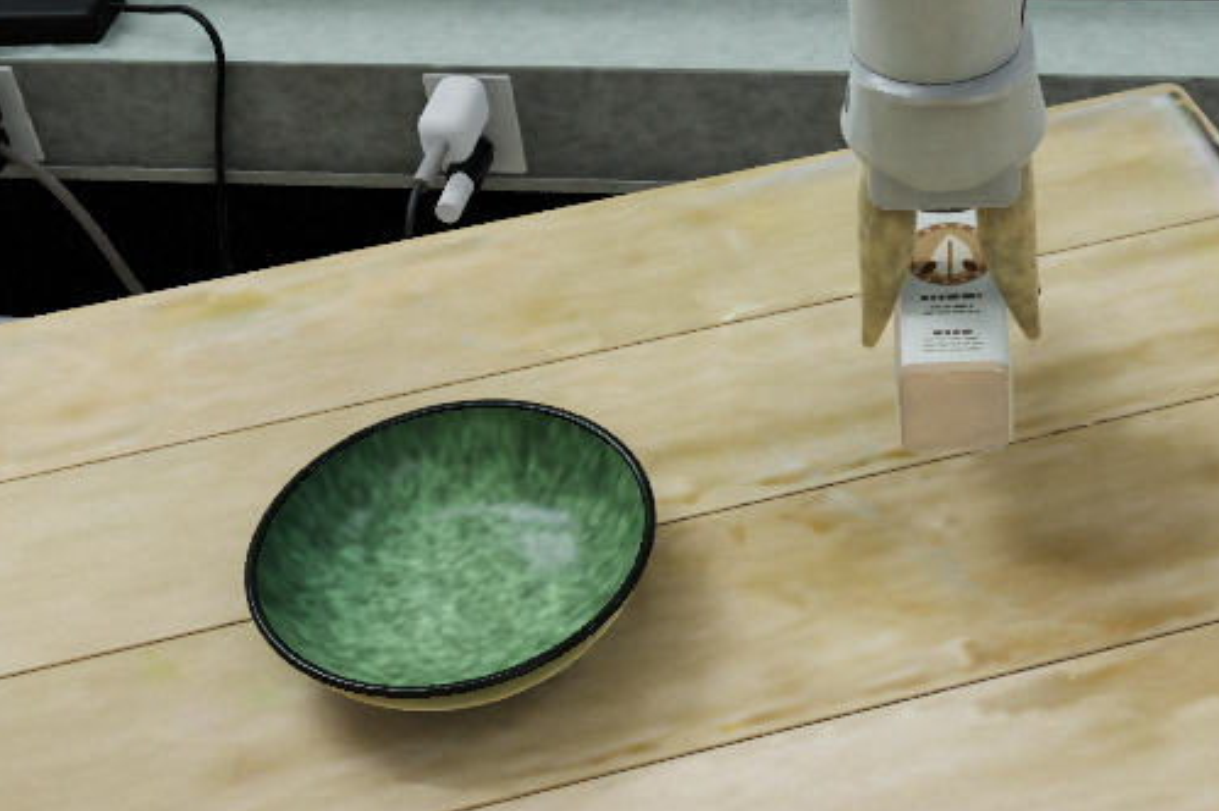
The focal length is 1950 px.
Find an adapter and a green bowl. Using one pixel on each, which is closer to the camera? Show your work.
Adapter: at (52, 3), depth ≈ 153.8 cm
Green bowl: at (453, 545), depth ≈ 101.3 cm
Depths: 101.3 < 153.8
Answer: green bowl
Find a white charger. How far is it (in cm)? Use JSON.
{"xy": [450, 128], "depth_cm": 142.0}
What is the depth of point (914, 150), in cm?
90.0
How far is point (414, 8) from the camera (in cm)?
154.7
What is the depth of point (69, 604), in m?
1.01
